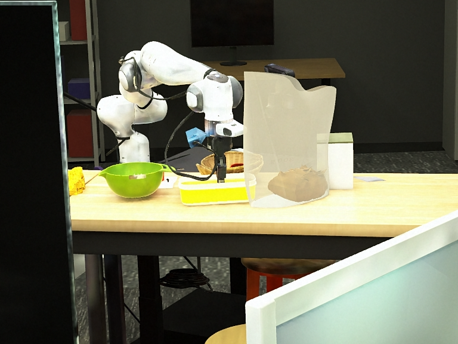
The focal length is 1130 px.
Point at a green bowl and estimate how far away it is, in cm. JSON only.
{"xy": [121, 179], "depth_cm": 353.2}
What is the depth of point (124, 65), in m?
3.795
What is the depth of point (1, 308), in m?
2.566
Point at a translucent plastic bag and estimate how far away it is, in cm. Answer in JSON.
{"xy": [282, 171], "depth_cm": 341.1}
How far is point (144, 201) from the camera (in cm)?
356.0
